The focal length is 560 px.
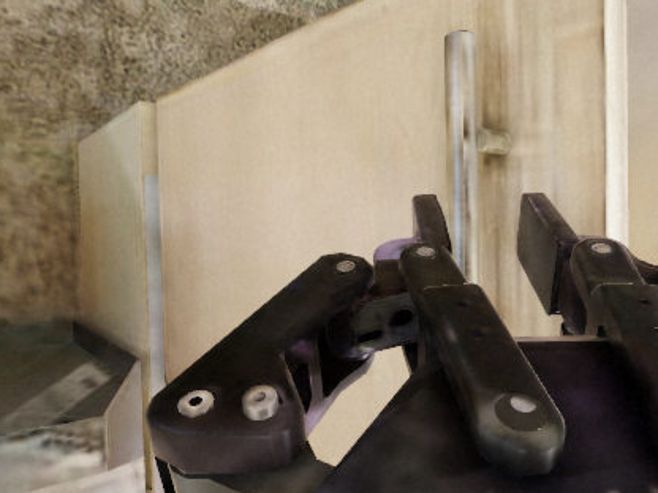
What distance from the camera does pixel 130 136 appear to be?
0.541 m

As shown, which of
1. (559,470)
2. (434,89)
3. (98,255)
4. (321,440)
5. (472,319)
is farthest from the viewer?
(98,255)

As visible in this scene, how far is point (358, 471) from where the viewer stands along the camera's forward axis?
0.076m

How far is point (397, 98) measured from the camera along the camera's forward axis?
26.9 cm

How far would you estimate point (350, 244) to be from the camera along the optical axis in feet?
0.987

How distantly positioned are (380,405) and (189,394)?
213 mm

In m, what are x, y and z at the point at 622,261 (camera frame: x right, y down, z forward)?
(0.064, 0.003, 0.116)

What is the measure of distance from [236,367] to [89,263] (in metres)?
0.676

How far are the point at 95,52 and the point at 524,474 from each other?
2.655ft

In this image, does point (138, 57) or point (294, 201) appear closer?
point (294, 201)

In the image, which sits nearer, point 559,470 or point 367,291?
point 559,470

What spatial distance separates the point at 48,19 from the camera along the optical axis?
2.374 feet

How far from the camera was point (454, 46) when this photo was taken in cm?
20.1

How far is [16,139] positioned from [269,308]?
71.4cm

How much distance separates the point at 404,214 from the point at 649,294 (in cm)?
17.5

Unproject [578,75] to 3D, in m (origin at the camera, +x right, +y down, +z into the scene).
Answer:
(0.091, -0.063, 0.196)

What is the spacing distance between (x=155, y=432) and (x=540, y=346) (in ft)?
0.214

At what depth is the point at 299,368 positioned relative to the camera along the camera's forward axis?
109 mm

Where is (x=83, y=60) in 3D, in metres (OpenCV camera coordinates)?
(-0.315, -0.240, 0.746)

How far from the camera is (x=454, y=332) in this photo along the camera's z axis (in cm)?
9.0

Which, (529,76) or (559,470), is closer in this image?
(559,470)

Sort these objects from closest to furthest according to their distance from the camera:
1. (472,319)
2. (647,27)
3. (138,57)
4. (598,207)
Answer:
1. (472,319)
2. (598,207)
3. (138,57)
4. (647,27)

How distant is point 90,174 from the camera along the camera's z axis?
2.250ft
